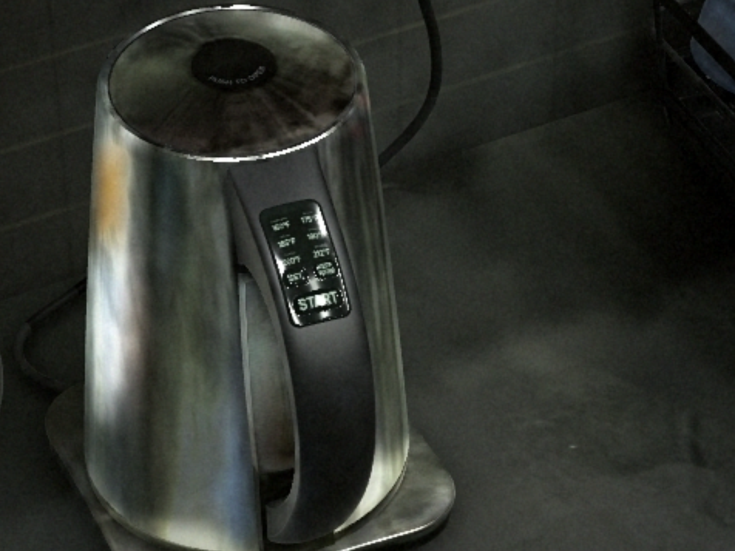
**Question:** How far would I have to move to get from the black dish rack at x=686, y=19 to the silver electric kettle at x=218, y=190 in a straight line? Round it.
**Answer:** 0.4m

**Question:** Pick the nearer of the surface at x=172, y=144 and the black cable at x=431, y=17.
**Answer:** the surface at x=172, y=144

**Question:** How far away does the silver electric kettle at x=218, y=190 sit from the point where this was shot? Round it.
**Answer:** 1.3m

**Question:** Can you tell how far the black dish rack at x=686, y=19 is from the camera? Round it.
**Answer:** 1.6m

**Question:** Quick sanity check: the surface at x=437, y=53 more than 0.9m out from the camera?
**Answer:** yep

**Question:** Distance from the surface at x=81, y=338 to the surface at x=484, y=372? Round it.
**Answer:** 0.2m

**Question:** I need the actual distance from the surface at x=539, y=446 to the black cable at x=431, y=17, not the on-screen one. Round it.
**Answer:** 0.2m

**Question:** how far apart the surface at x=172, y=144 and the surface at x=513, y=533
Round it.
**Answer:** 0.3m

